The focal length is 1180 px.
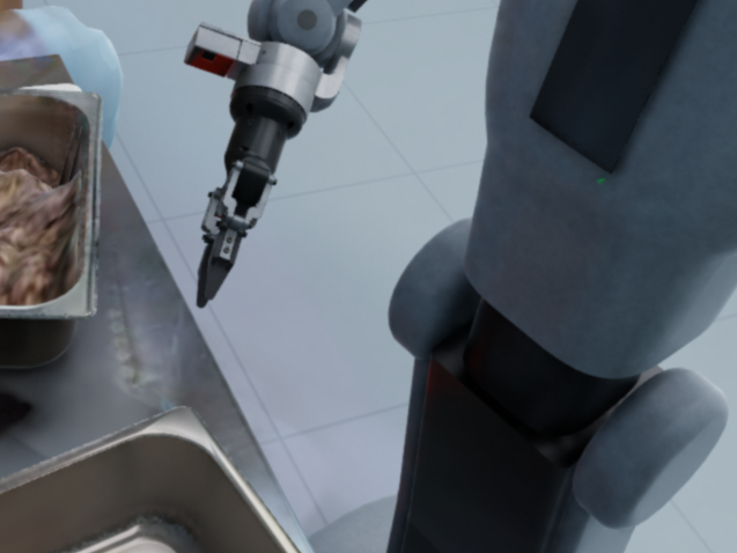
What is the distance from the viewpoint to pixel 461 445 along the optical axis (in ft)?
3.482

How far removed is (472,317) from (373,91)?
6.221ft

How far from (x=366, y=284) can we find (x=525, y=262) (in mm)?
1509

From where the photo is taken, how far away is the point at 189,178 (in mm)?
2516

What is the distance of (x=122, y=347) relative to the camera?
3.502ft

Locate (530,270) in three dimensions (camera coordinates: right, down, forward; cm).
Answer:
(11.7, -0.5, 86.9)

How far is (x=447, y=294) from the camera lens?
998 mm

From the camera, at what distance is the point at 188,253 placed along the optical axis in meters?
2.344

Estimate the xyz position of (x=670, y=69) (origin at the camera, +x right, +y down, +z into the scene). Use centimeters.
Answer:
(17.8, -12.2, 71.3)

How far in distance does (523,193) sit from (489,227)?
0.054 m

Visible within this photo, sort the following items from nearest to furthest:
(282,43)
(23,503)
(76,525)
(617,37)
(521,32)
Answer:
(617,37) < (521,32) < (23,503) < (76,525) < (282,43)

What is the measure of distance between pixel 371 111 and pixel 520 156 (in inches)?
79.82

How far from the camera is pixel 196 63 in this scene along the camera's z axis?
42.76 inches

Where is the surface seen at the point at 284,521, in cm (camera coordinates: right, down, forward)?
(-6.9, 20.0, 96.3)

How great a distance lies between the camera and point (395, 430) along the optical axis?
210.6 cm

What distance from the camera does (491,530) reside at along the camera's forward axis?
110.3 centimetres

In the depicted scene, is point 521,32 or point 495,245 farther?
point 495,245

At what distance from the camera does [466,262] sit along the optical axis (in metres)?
0.936

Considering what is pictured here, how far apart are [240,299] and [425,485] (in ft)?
3.824

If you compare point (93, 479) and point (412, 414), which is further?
point (412, 414)

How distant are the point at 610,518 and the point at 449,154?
187.0 centimetres

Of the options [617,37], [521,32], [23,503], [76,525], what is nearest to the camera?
[617,37]

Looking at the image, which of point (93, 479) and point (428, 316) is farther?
point (428, 316)
